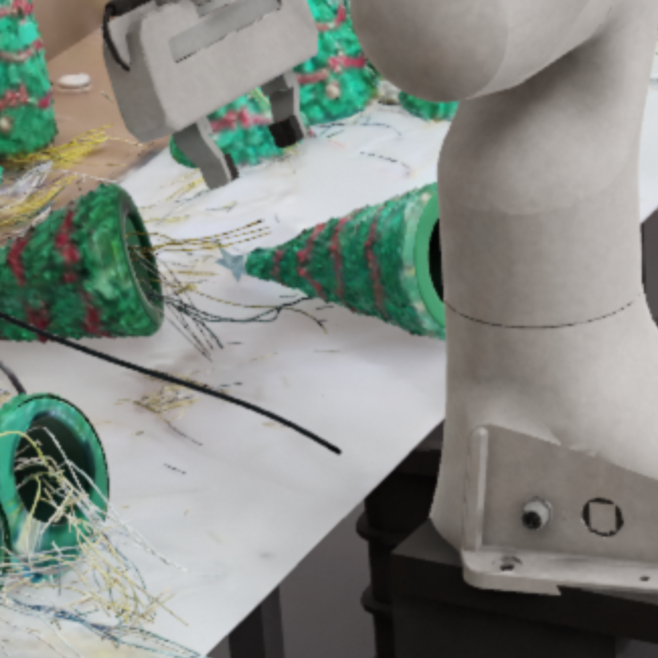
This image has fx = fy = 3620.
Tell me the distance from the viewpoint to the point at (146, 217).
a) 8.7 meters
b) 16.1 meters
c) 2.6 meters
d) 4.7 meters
c
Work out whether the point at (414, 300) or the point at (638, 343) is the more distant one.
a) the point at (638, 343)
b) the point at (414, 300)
b
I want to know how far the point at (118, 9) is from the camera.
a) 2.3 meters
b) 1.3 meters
a
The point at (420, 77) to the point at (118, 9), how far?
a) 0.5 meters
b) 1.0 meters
a
